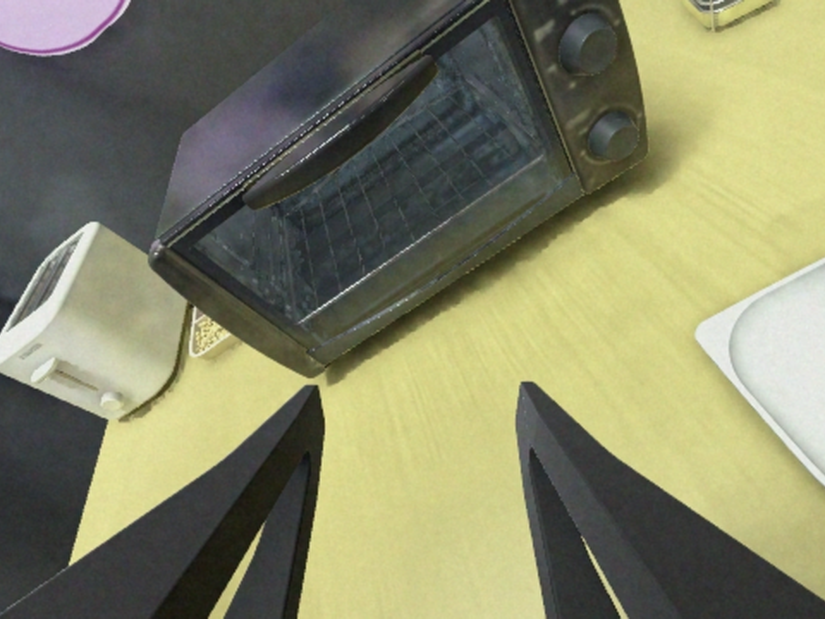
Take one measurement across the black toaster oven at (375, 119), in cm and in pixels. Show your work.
Actual span: about 26.9 cm
Endpoints: (313, 26), (473, 267)
Span in the image = sqrt((473 - 313)^2 + (267 - 26)^2) = 289 px
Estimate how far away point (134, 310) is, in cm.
62.1
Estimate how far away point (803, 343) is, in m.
0.277
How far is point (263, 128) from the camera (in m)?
0.357
